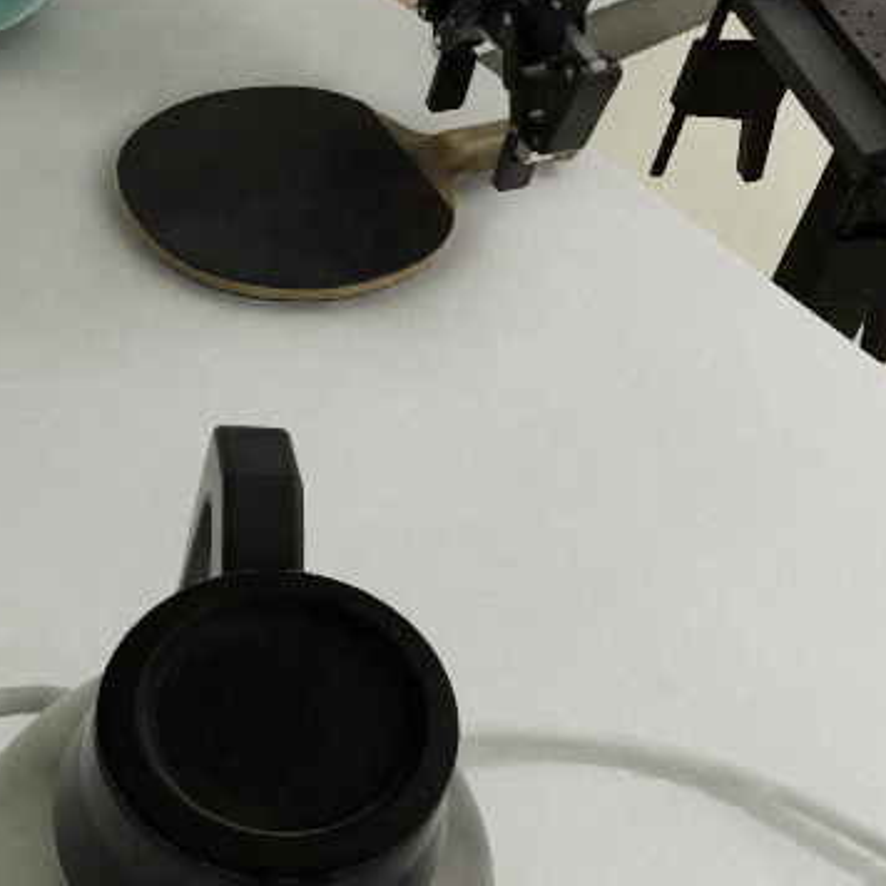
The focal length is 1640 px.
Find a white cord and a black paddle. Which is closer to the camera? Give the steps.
White cord: at (847, 822), depth ≈ 64.0 cm
Black paddle: at (225, 225), depth ≈ 78.1 cm
Comparison: 64.0 < 78.1
Closer to the camera: white cord
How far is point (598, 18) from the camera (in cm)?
257.1
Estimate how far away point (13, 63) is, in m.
0.838
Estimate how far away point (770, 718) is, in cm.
68.3
